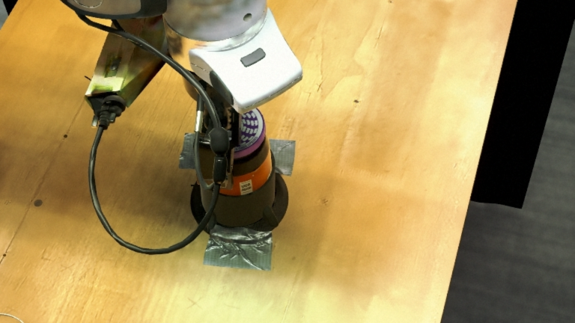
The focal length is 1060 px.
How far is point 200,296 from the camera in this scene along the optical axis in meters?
1.070

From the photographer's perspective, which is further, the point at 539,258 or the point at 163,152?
the point at 539,258

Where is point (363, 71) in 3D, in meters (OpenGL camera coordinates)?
(0.088, 0.105, -1.229)

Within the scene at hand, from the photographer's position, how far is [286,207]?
1123 millimetres

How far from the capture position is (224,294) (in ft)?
3.512

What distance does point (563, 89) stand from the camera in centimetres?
228.6

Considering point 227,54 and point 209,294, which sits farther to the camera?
point 209,294

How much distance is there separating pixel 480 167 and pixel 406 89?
0.854 meters

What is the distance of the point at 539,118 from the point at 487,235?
315mm

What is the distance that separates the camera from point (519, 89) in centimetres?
181.9

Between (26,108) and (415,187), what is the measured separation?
0.453 meters

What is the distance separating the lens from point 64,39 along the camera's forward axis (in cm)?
127.2

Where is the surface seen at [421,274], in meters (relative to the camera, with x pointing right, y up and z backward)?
(0.136, -0.115, -1.076)

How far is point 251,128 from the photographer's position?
40.20 inches

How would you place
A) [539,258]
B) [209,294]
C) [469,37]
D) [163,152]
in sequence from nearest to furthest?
[209,294]
[163,152]
[469,37]
[539,258]

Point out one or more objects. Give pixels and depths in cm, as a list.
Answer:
- black round holder (261, 215): 110.5 cm

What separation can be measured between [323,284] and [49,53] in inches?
17.68

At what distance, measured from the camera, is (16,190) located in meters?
1.151
